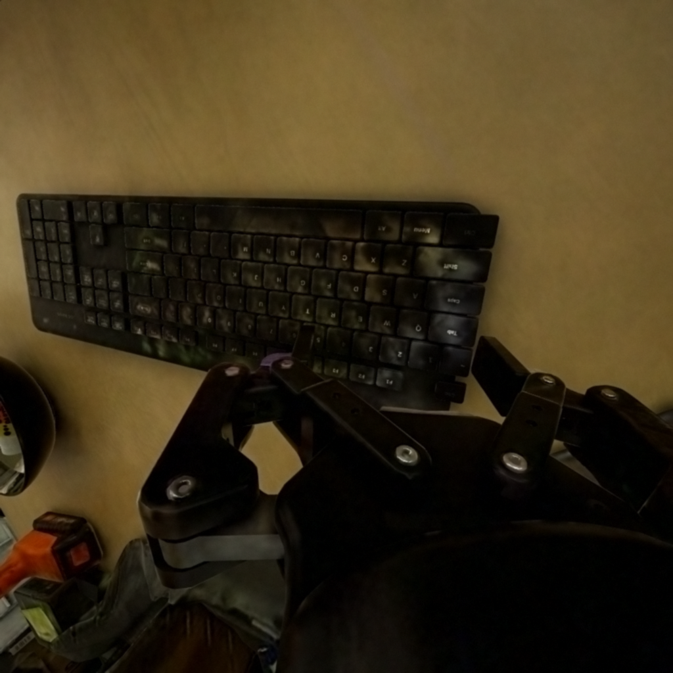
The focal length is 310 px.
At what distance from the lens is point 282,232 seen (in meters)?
0.214

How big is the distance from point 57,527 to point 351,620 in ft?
2.102

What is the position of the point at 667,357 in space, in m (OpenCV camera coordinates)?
(0.185, 0.012, 0.176)

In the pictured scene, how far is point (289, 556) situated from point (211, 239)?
0.226 m

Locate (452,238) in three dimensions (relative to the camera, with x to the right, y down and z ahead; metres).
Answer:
(0.066, -0.055, 0.178)

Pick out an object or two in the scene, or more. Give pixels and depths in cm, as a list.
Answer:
- orange power drill [33, 564]: 44.3 cm

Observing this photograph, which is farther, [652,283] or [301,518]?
[652,283]

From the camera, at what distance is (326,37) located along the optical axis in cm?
19.6

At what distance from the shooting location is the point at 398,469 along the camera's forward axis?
0.069 metres

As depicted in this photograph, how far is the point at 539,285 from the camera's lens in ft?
0.621

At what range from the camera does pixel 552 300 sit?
0.189 meters

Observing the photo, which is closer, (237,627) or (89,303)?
(89,303)

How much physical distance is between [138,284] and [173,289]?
3.9cm

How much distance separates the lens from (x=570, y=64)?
160 mm

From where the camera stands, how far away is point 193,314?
0.255 m

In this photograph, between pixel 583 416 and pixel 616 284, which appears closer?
pixel 583 416

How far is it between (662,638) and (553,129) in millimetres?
216

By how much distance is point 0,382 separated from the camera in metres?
0.350
